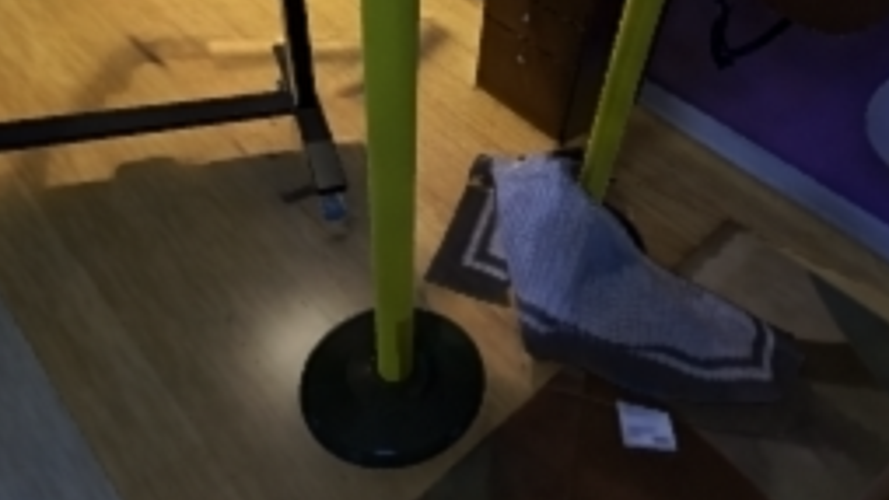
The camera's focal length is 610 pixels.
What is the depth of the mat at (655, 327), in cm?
142.1
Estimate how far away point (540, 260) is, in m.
1.277
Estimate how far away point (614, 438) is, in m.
1.189
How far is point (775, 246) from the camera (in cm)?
165.3
